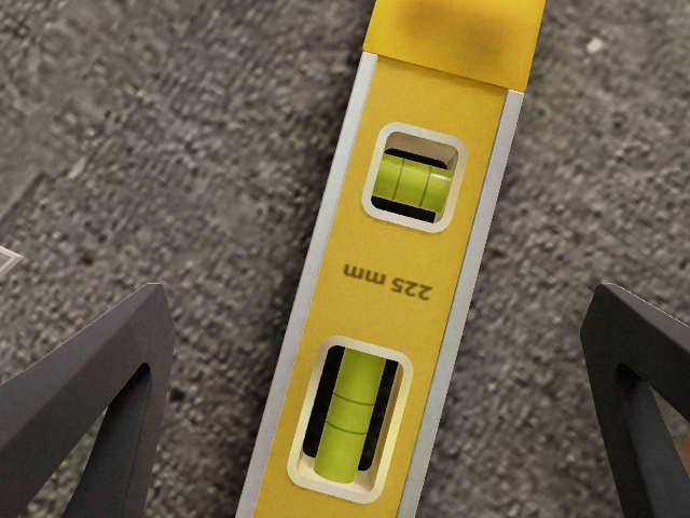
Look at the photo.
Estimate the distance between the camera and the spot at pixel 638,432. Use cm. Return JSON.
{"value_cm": 9.4}

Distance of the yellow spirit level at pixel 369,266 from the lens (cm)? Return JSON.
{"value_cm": 12.9}

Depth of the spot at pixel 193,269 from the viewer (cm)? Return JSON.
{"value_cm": 14.5}

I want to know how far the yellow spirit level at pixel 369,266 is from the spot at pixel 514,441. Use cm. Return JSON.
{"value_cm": 6.0}

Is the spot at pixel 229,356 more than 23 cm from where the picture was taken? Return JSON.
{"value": false}

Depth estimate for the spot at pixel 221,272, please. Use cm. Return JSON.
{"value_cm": 14.5}

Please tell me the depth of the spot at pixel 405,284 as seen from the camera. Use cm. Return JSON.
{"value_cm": 12.8}

